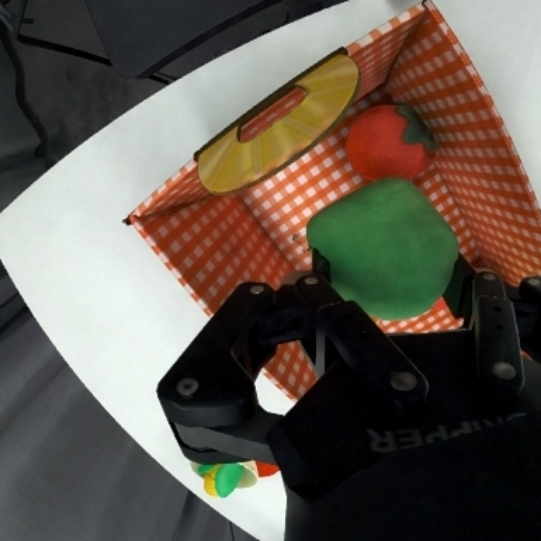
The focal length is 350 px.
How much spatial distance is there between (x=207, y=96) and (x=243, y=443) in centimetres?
22.8

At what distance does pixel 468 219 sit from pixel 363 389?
0.203m

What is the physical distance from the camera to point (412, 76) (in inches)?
6.30

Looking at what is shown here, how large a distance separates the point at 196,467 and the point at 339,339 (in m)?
0.384

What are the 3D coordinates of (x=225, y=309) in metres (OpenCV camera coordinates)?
(-0.014, 0.012, 0.107)

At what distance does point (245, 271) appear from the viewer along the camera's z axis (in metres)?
0.218

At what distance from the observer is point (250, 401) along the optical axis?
77 millimetres

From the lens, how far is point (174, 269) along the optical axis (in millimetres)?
177

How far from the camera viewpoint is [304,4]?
2.527 ft

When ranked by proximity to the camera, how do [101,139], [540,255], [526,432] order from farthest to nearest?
[101,139], [540,255], [526,432]

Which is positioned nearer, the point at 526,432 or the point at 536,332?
the point at 526,432

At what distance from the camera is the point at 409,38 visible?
135 mm

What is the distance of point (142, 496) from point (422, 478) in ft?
3.983

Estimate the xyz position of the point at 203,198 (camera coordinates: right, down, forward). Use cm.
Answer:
(-4.1, -4.2, 20.3)

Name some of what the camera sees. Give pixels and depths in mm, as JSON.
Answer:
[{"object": "red toy", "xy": [384, 144], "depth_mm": 181}, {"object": "green plush toy", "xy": [392, 263], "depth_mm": 128}]

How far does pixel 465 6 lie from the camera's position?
170 mm

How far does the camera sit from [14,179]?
0.882m

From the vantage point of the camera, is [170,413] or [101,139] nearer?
[170,413]
